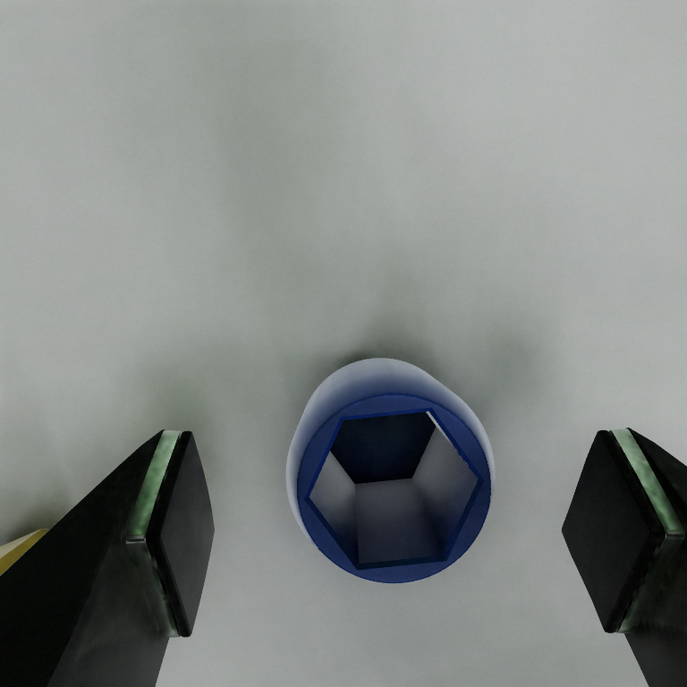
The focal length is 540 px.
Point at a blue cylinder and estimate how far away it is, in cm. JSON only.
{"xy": [453, 468], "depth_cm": 11.6}
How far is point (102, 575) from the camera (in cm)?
6.7
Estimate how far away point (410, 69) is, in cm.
14.1
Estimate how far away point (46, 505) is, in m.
0.15
